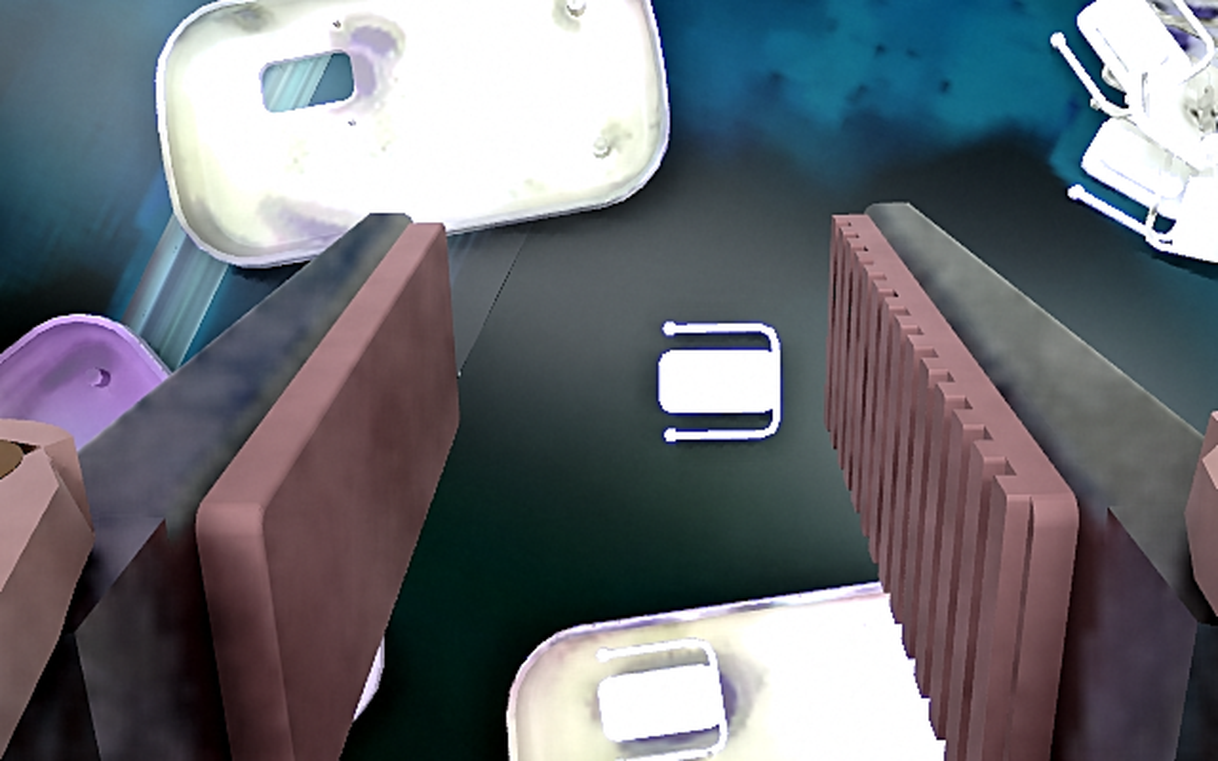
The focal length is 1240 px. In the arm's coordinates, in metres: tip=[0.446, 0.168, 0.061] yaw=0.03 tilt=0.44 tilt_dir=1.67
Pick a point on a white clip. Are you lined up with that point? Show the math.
White clip: pixel (743, 381)
Where the gripper would land: (661, 397)
Gap right in the picture ≈ 0.014 m
Gap up in the picture ≈ 0.003 m
Picture right, in the arm's axes = (cos(yaw), sin(yaw)) = (cos(0.03), sin(0.03)) = (1.000, 0.030)
Picture up, in the arm's axes = (-sin(yaw), cos(yaw)) = (-0.030, 1.000)
Move = gap right × picture right + gap up × picture up = 0.014 × (1.000, 0.030) + 0.003 × (-0.030, 1.000) = (0.014, 0.003) m
Goal = tip + move = (0.446, 0.168) + (0.014, 0.003) = (0.460, 0.171) m
Length of the move = √(0.014² + 0.003²) = 0.014 m
Lined up (within 0.02 m)? 0.014 < 0.02, so yes
